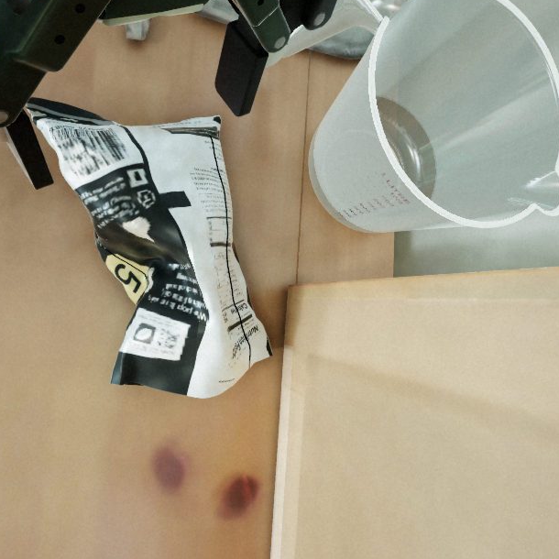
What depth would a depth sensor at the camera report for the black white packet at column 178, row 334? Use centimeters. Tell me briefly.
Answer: The depth is 20.1 cm.
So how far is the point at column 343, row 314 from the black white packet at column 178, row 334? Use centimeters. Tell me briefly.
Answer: 8.8 cm or so.
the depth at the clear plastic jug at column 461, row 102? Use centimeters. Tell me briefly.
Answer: Looks like 26.8 cm.
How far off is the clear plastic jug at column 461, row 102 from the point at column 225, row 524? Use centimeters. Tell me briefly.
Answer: Close to 33.8 cm.
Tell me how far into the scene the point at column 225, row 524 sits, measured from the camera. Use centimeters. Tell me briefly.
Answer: Maybe 27.1 cm.
